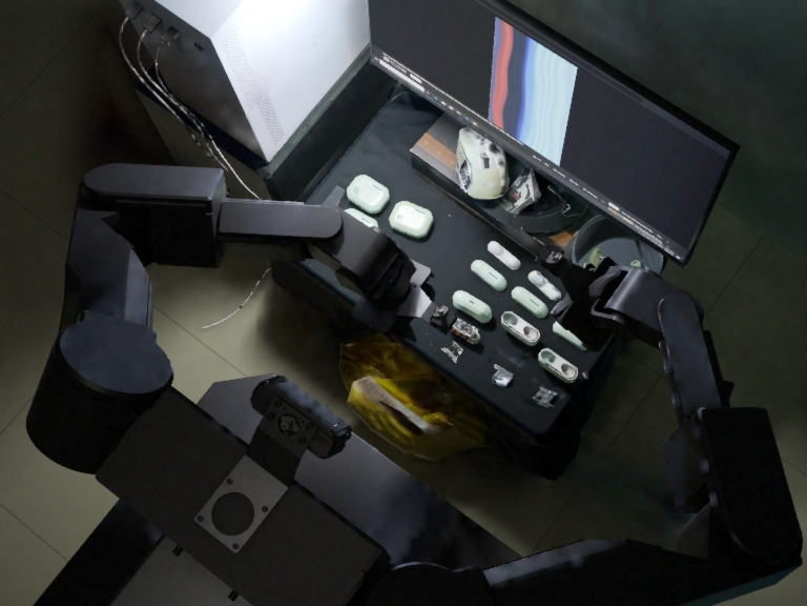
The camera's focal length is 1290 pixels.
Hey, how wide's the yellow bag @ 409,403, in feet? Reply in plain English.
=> Edge to edge, the yellow bag @ 409,403 spans about 0.4 ft.
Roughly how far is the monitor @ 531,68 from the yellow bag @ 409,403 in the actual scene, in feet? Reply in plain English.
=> The direct distance between the monitor @ 531,68 and the yellow bag @ 409,403 works out to 2.0 ft.
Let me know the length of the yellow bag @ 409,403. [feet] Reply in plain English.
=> The span of the yellow bag @ 409,403 along its longest direction is 0.7 ft.
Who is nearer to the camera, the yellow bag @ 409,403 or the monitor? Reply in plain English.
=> Comparing how far the yellow bag @ 409,403 and the monitor are from the camera, the nearer is the monitor.
